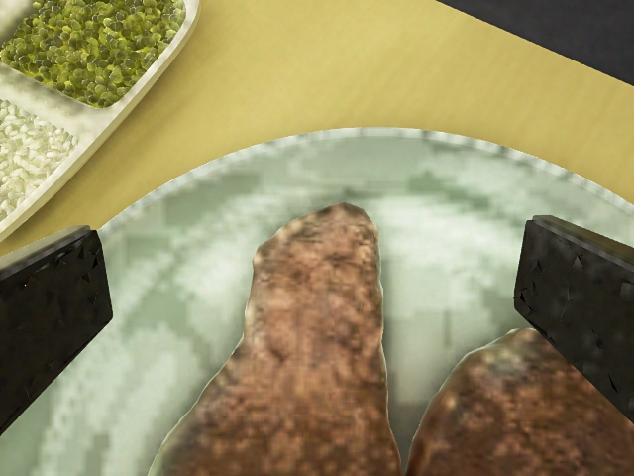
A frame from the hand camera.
The camera's distance to pixel column 589, row 140 is greater than its distance to pixel column 11, row 404 by 98 mm.
In the real scene, pixel column 314, row 390 and pixel column 11, row 404 are separated by 67 mm, point to point.
The real-world distance between pixel column 589, row 140 and pixel column 412, row 204 is approximately 85 mm.
From where the picture was taken, pixel column 606, row 88 is about 170 mm away.
Pixel column 0, row 372 lies at a distance from pixel column 602, row 467 of about 131 mm.
The depth of pixel column 412, row 204 is 137 mm.
